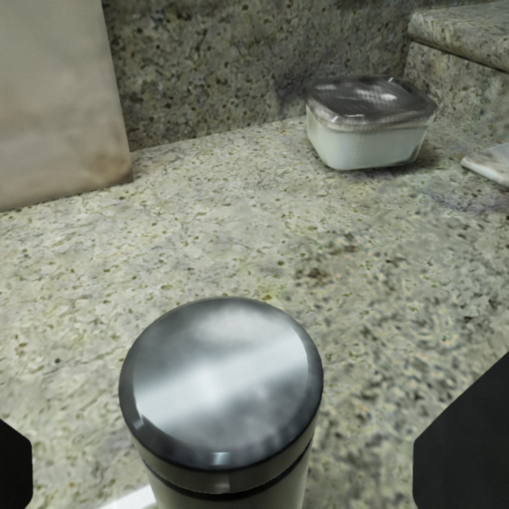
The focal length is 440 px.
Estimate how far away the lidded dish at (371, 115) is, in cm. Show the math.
Actual size ≈ 14.6 cm
Edges: (307, 126), (438, 115)
Size in the image = sqrt((438 - 307)^2 + (126 - 115)^2) = 131 px
Distance from the camera = focal length * actual size / size in the image = 440 * 14.6 / 131 = 49.0 cm
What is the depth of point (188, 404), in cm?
13.0
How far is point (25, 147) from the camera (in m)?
0.421
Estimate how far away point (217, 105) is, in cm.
55.4
